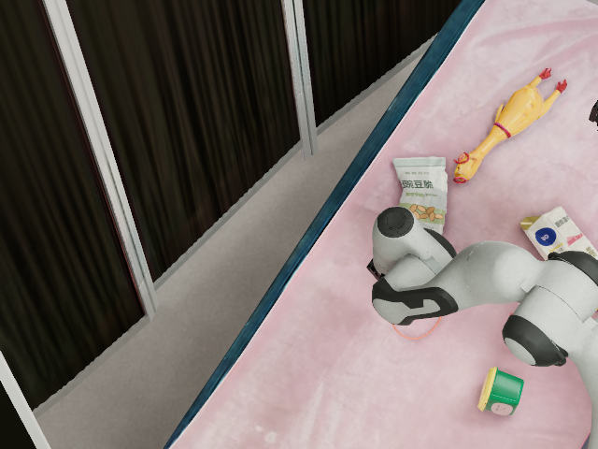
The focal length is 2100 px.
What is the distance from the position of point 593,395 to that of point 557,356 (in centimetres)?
13.2

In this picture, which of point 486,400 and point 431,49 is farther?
point 431,49

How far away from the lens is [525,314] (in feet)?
11.60

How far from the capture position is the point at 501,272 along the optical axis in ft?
11.72

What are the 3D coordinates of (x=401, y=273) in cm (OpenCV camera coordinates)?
(18.9, 9.1, 386.7)

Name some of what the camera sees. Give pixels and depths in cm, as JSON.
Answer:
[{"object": "yellow rubber chicken", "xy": [523, 113], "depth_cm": 436.9}, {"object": "green yellow box", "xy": [502, 397], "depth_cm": 407.4}]

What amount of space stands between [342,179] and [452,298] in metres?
0.75

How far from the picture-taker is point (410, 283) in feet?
12.65

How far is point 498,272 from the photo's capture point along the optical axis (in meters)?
3.57

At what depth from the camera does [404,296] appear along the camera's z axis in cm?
379.7

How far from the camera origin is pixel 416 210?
4321 mm

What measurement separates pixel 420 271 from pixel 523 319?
37.5 centimetres

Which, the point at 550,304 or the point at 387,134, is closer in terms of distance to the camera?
the point at 550,304

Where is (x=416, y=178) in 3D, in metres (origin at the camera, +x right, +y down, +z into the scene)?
(0.244, -0.096, 4.362)

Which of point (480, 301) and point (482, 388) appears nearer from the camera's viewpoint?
point (480, 301)

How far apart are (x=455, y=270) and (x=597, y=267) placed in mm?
264

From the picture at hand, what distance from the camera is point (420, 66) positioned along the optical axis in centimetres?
449.9

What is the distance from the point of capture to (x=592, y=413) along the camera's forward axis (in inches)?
145.68
